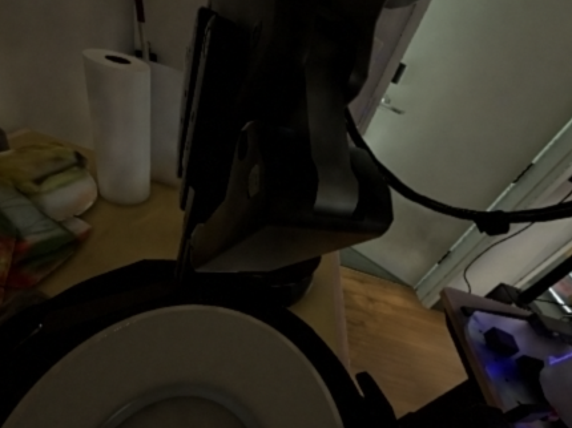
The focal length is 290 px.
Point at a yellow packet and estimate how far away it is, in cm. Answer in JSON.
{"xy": [23, 162], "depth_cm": 56.2}
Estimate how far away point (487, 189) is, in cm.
156.6
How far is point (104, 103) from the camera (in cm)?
50.6
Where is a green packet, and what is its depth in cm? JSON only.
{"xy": [31, 239], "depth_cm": 48.0}
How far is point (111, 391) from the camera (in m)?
0.262
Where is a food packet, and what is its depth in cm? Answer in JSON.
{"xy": [79, 194], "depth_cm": 58.4}
